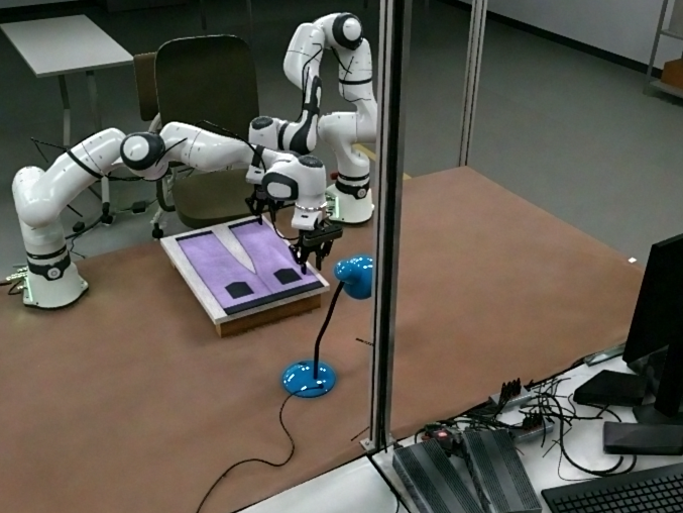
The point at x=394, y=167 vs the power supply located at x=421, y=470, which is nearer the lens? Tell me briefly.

Going with the point at x=394, y=167.

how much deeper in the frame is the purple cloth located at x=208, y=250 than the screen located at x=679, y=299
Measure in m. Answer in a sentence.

It's 0.7 metres deeper.

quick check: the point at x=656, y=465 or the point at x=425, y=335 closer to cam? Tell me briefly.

Should be the point at x=656, y=465.

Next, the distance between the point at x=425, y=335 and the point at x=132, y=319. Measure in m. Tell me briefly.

Approximately 0.9 metres.

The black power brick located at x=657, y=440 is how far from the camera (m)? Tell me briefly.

Somewhere near 1.8 metres.

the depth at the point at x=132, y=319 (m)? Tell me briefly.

Depth: 2.2 metres.

